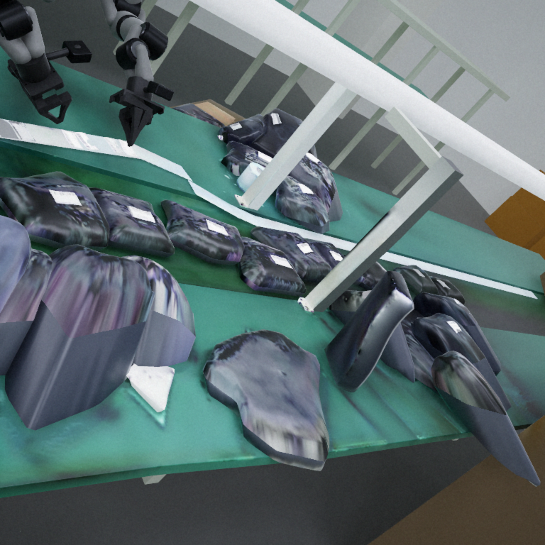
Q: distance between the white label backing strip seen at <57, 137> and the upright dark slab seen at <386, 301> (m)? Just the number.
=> 0.77
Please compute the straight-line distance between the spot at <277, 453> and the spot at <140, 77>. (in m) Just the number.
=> 0.83
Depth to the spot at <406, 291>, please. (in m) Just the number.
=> 1.37
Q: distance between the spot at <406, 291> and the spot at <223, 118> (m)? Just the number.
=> 1.11
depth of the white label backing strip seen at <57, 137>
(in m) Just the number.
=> 1.40
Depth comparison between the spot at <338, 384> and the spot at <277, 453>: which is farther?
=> spot at <338, 384>
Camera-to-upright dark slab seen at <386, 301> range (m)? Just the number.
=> 1.34
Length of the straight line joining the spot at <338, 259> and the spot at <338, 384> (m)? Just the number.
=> 0.51
